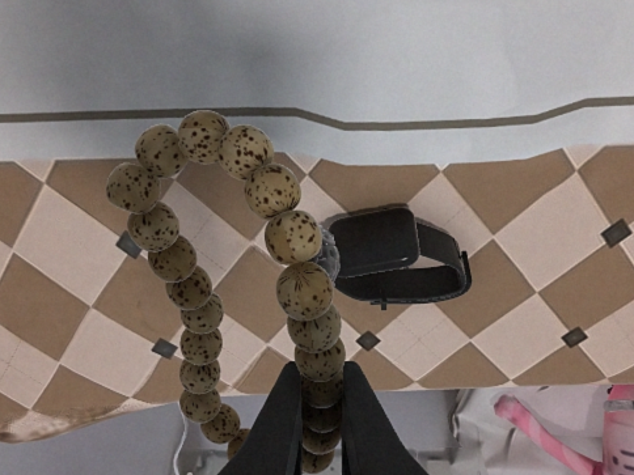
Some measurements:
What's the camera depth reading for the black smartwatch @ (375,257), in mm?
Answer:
280 mm.
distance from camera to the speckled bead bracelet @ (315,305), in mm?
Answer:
104 mm.
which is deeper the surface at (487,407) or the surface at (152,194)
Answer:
The surface at (487,407).
